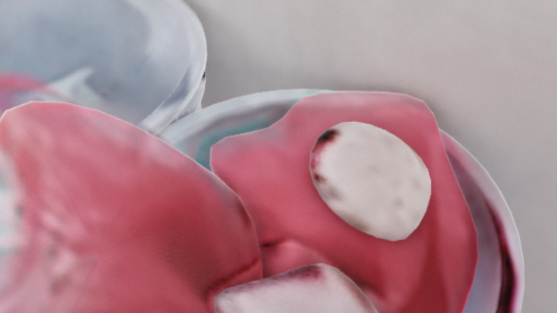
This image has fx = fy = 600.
* **sensor-to-spot at x=381, y=124 distance:** 51.4 cm.
* **measured depth of the spot at x=131, y=303:** 39.1 cm.
* **less depth (the spot at x=127, y=266 vs the spot at x=63, y=128):** The spot at x=127, y=266.
* **the spot at x=82, y=185 depth (from camera):** 44.8 cm.
* **the spot at x=258, y=186 camera depth:** 49.1 cm.
* **lens-to-spot at x=390, y=228 distance:** 42.5 cm.
